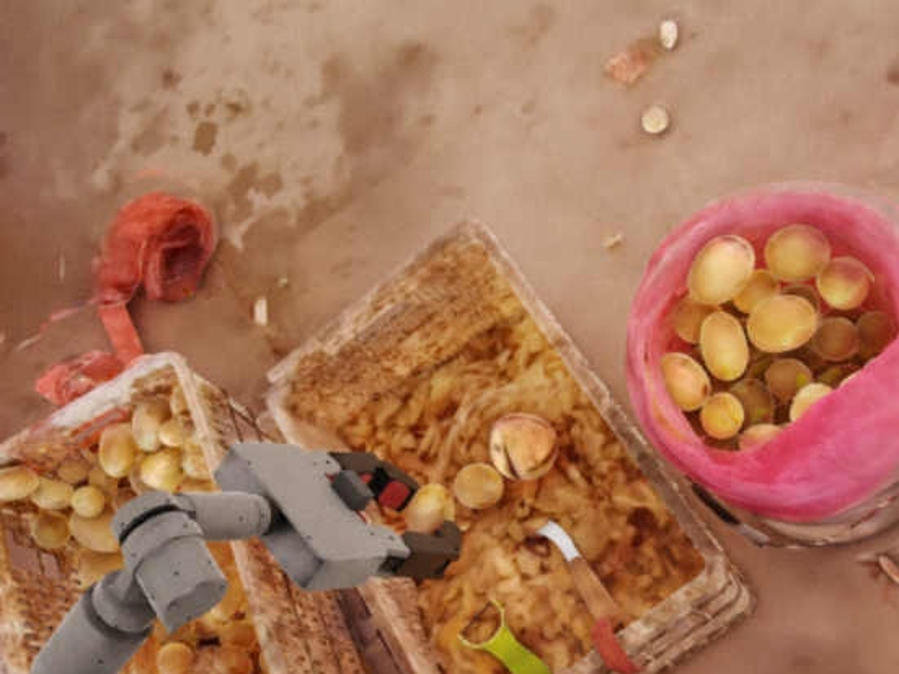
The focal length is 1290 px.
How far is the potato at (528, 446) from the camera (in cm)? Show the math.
Real size ≈ 8.2 cm
Edges: (489, 446), (557, 446)
Size in pixels = 557 − 489 = 68 px
Distance from the camera = focal length × real size / size in pixels = 1290 × 8.2 / 68 = 155.6 cm
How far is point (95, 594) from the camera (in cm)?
117.2
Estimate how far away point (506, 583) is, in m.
1.469
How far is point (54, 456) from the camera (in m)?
1.734
